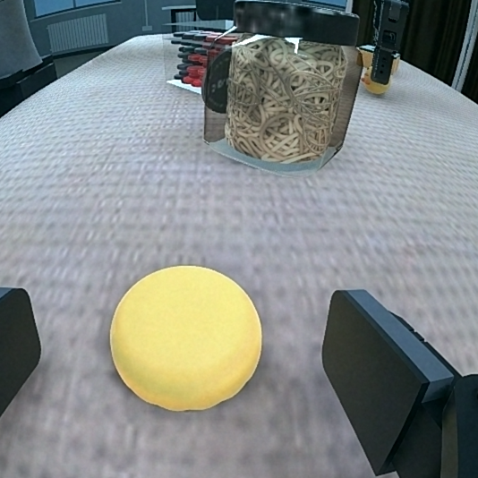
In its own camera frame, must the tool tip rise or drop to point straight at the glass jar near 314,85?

up

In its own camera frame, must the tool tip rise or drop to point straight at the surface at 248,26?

up

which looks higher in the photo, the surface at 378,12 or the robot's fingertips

the surface at 378,12

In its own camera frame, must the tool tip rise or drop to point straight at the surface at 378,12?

up

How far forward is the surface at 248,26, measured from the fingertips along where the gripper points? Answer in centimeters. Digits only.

8.5

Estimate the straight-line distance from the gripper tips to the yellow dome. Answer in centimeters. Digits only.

1.0

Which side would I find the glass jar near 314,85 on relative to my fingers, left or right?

right

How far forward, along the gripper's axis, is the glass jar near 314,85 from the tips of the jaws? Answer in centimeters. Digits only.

7.2

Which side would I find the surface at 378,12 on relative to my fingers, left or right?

right

